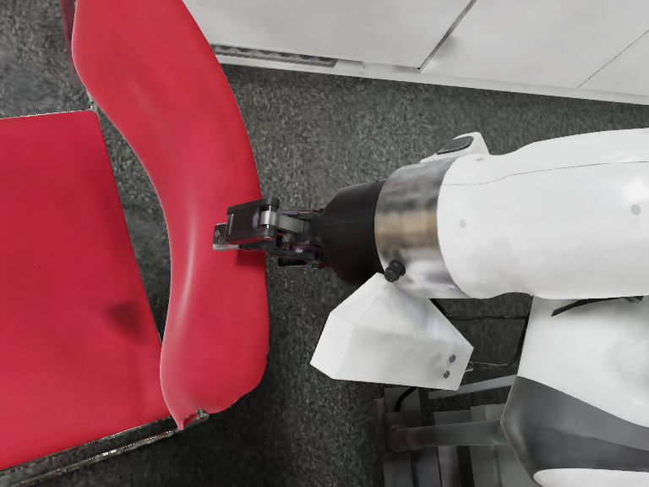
### how far away is the surface at [94, 469] from the camera in this shot
[1] 0.124 m
[2] 0.531 m
[3] 0.257 m
[4] 1.099 m
4

### Based on this photo, what's the distance between the surface at [493, 114] and the surface at [272, 152]?
[1] 1.121 m
[2] 0.634 m
2

### Tell me how far into the scene the surface at [272, 152] sits, measured from the camera.
[1] 7.823 m
[2] 1.408 m
[3] 4.417 m
[4] 2.493 m
2

### Looking at this photo, what's the depth of the surface at [17, 469]?
[1] 0.359 m
[2] 0.694 m
[3] 0.186 m
2

### How far do you reckon the surface at [153, 240] is from the surface at [17, 469]?
[1] 1.352 m
[2] 2.923 m
[3] 6.322 m
[4] 0.625 m
4

### Find the depth of the surface at [493, 288].
[1] 0.349 m
[2] 0.748 m
1

### What's the additional depth of the surface at [493, 114] compared with the surface at [174, 461]?
[1] 0.299 m
[2] 0.500 m
2

